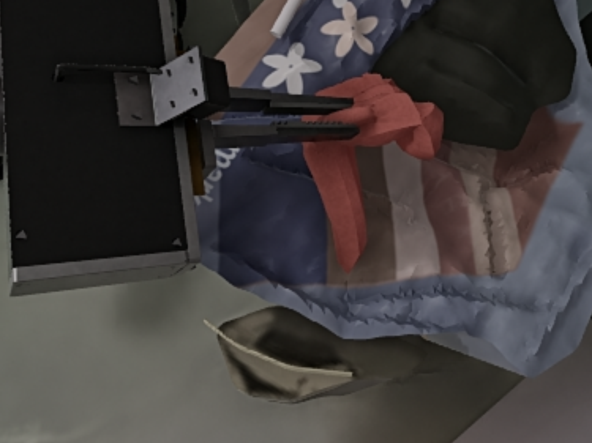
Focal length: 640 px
The camera is separated from the point at (x=19, y=101) by 289 mm.
The camera is separated from the red cloth at pixel (x=376, y=107) by 377 mm.
The camera is separated from the point at (x=5, y=130) by 284 mm.
The camera is separated from the point at (x=406, y=115) by 382 mm.
The camera is separated from the point at (x=166, y=68) by 306 mm.
